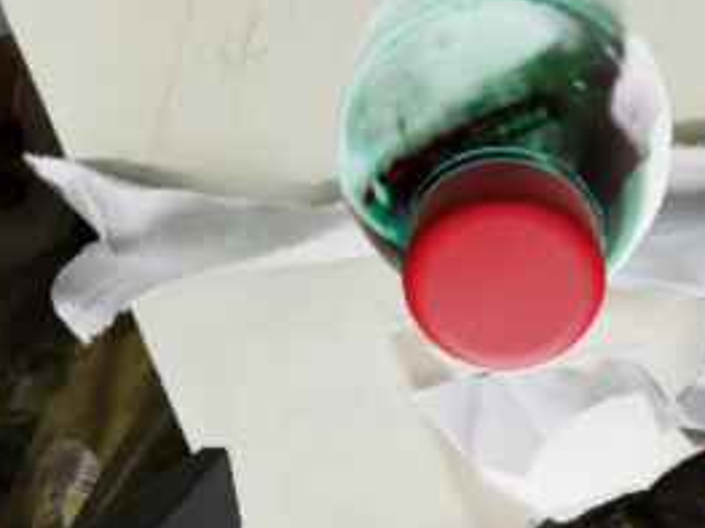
### Which is more close to camera, the white fabric scrap at (x=499, y=424) or pixel (x=132, y=365)? Use a full sentence.
Out of the white fabric scrap at (x=499, y=424) and pixel (x=132, y=365), closest to the camera is the white fabric scrap at (x=499, y=424).

### Please tell me the depth of the green water bottle at (x=473, y=81) as seen from the camera. Report lengths in millimetres. Use a full sentence.
Along the camera's viewing axis, the green water bottle at (x=473, y=81) is 165 millimetres out.

### Which is nearest the camera out of pixel (x=14, y=132) and pixel (x=692, y=159)? Use a full sentence.
Measured from the camera, the closer of pixel (x=14, y=132) and pixel (x=692, y=159) is pixel (x=692, y=159).

### Please identify which of pixel (x=526, y=38) and pixel (x=478, y=451) is nearest the camera. Use a full sentence.
From the camera's viewpoint, the closer of pixel (x=526, y=38) and pixel (x=478, y=451) is pixel (x=526, y=38).

### Is pixel (x=247, y=264) located more distant from the camera compared to pixel (x=481, y=320)? Return a boolean.
true

### Roughly how far is the white fabric scrap at (x=499, y=424) from the green water bottle at (x=473, y=81) in the actual scene in millimetres? Use a full sentence.
A string stretched from the white fabric scrap at (x=499, y=424) to the green water bottle at (x=473, y=81) would measure 257 millimetres.

